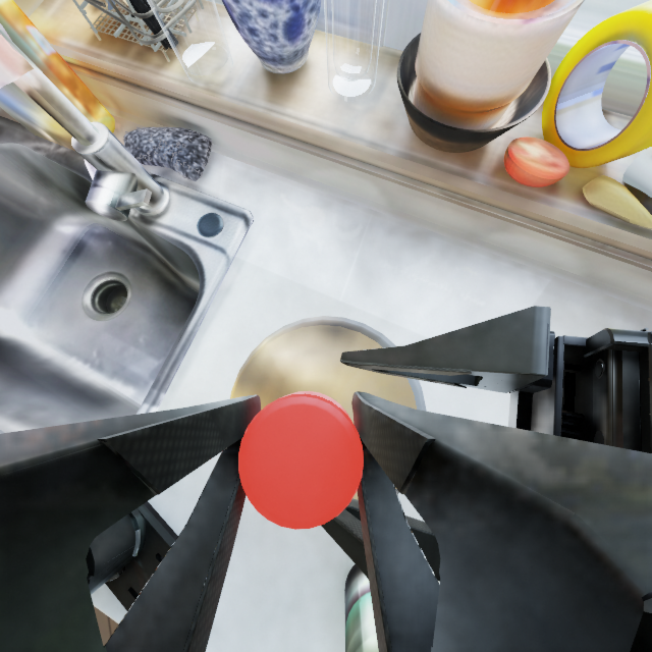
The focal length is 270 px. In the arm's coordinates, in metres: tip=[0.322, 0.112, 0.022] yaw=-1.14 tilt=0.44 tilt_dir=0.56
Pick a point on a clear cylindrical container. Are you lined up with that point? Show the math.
Clear cylindrical container: pixel (354, 32)
Spot straight below the gripper: (310, 408)
Offset right in the picture ~ 0.026 m
Offset up in the picture ~ 0.349 m
Picture right, in the arm's axes = (cos(yaw), sin(yaw)) = (cos(-1.14), sin(-1.14)) = (0.418, -0.909)
Picture up, in the arm's axes = (-sin(yaw), cos(yaw)) = (0.909, 0.418)
Move = offset right * picture right + offset up * picture up = 0.026 * (0.418, -0.909) + 0.349 * (0.909, 0.418) = (0.328, 0.122) m
Target = tip + move = (0.322, 0.112) + (0.328, 0.122) = (0.650, 0.234) m
Distance to move = sqrt(0.328**2 + 0.122**2) = 0.350 m
Lined up (within 0.02 m)? 0.350 >= 0.02, so no
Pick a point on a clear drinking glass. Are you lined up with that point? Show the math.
Clear drinking glass: pixel (199, 62)
Spot straight below the gripper: (310, 408)
Offset right in the picture ~ -0.158 m
Offset up in the picture ~ 0.391 m
Picture right, in the arm's axes = (cos(yaw), sin(yaw)) = (cos(-1.14), sin(-1.14)) = (0.418, -0.909)
Picture up, in the arm's axes = (-sin(yaw), cos(yaw)) = (0.909, 0.418)
Move = offset right * picture right + offset up * picture up = -0.158 * (0.418, -0.909) + 0.391 * (0.909, 0.418) = (0.289, 0.307) m
Target = tip + move = (0.322, 0.112) + (0.289, 0.307) = (0.611, 0.419) m
Distance to move = sqrt(0.289**2 + 0.307**2) = 0.422 m
Lined up (within 0.02 m)? 0.422 >= 0.02, so no
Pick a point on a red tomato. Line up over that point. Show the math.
Red tomato: pixel (554, 165)
Spot straight below the gripper: (310, 408)
Offset right in the picture ~ 0.230 m
Offset up in the picture ~ 0.228 m
Picture right, in the arm's axes = (cos(yaw), sin(yaw)) = (cos(-1.14), sin(-1.14)) = (0.418, -0.909)
Picture up, in the arm's axes = (-sin(yaw), cos(yaw)) = (0.909, 0.418)
Move = offset right * picture right + offset up * picture up = 0.230 * (0.418, -0.909) + 0.228 * (0.909, 0.418) = (0.303, -0.114) m
Target = tip + move = (0.322, 0.112) + (0.303, -0.114) = (0.625, -0.002) m
Distance to move = sqrt(0.303**2 + (-0.114)**2) = 0.324 m
Already lined up (within 0.02 m)? 0.324 >= 0.02, so no
